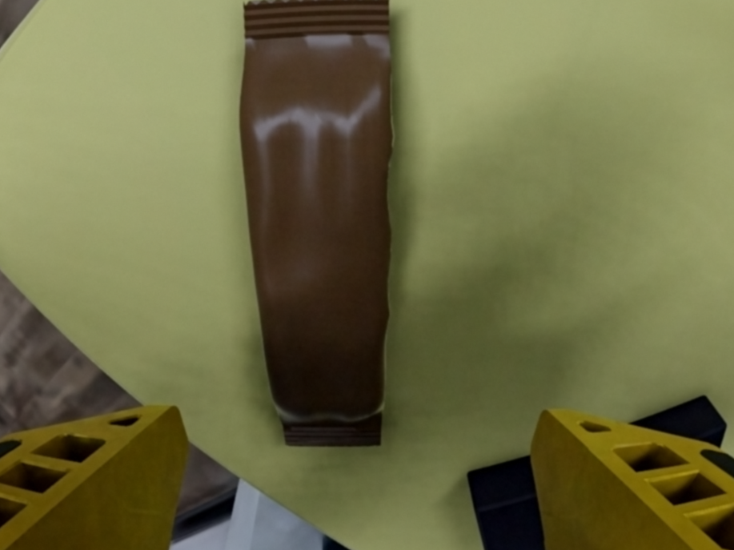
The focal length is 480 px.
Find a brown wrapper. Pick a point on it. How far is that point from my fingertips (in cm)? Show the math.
Where the fingertips would meet: pixel (356, 431), depth: about 9.7 cm
Brown wrapper: pixel (295, 234), depth: about 13.6 cm
Ahead = object depth - fingertip depth = 13.6 - 9.7 = 3.9 cm
Right of the fingertips: about -1.7 cm
Down from the fingertips: about -4.6 cm
Distance = sqrt(ahead^2 + right^2 + down^2) = sqrt(3.9^2 + (-1.7)^2 + (-4.6)^2) = 6.3 cm
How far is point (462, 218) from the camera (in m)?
0.16
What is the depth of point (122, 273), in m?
0.17
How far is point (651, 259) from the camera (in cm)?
17.0
